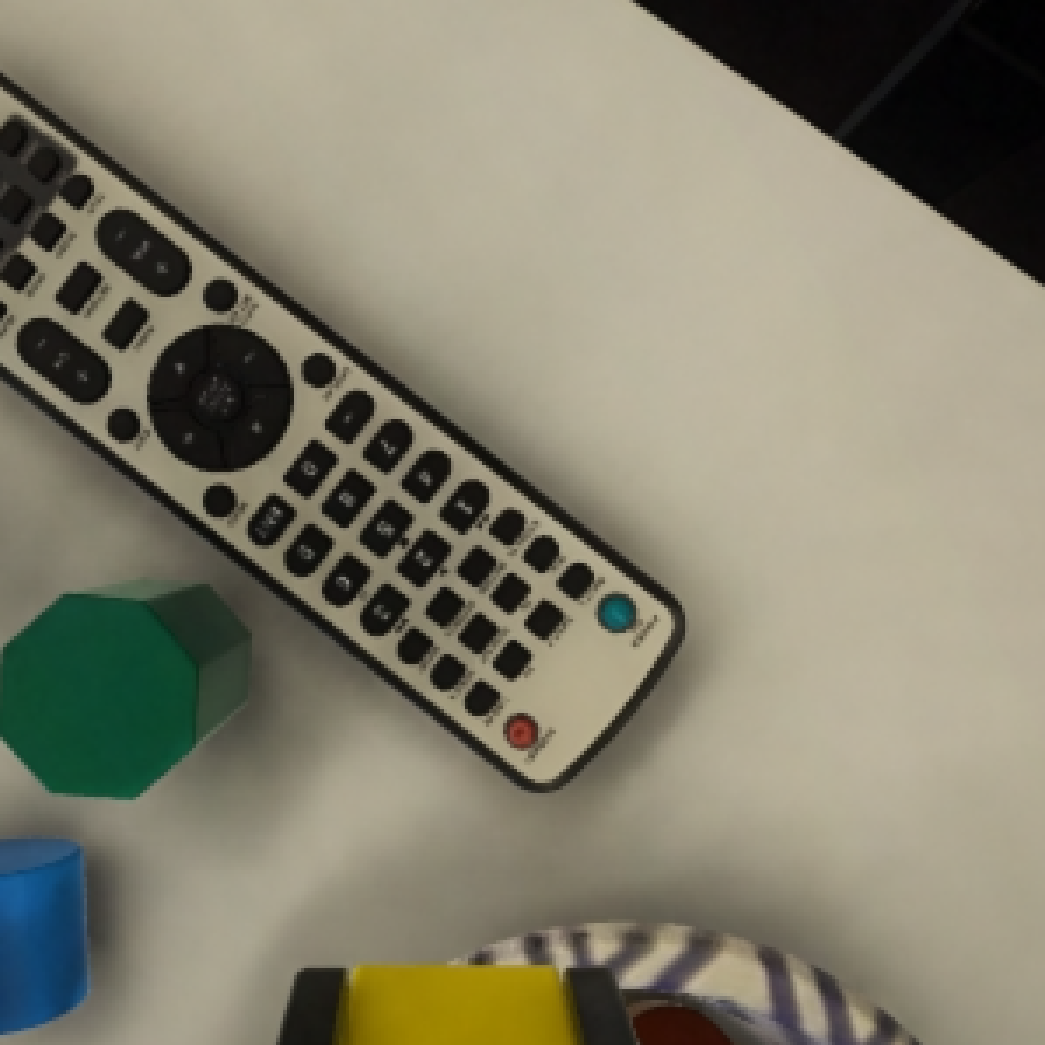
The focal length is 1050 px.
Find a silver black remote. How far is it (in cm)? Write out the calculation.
Pixel: (197, 337)
Endpoints: (158, 503), (308, 311)
Size in pixels = √((308 − 158)² + (503 − 311)²) = 244 px
Actual size ≈ 5.0 cm
Depth = focal length × actual size / size in pixels = 1050 × 5.0 / 244 = 21.5 cm
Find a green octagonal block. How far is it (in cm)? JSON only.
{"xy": [159, 662], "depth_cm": 19.7}
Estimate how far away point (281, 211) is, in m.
0.234
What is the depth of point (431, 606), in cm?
21.3
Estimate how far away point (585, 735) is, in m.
0.214
